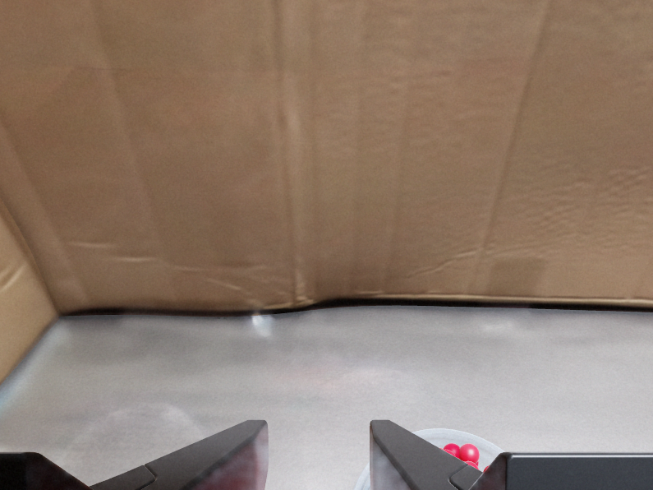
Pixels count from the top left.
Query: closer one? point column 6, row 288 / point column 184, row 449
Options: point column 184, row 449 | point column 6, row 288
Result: point column 184, row 449
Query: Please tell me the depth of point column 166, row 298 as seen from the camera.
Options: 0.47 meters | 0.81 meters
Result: 0.47 meters
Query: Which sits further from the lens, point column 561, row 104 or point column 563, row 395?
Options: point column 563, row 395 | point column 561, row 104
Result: point column 563, row 395
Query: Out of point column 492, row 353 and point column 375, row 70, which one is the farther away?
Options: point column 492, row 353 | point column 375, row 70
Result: point column 492, row 353
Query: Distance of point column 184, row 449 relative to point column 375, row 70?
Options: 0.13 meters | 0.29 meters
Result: 0.29 meters
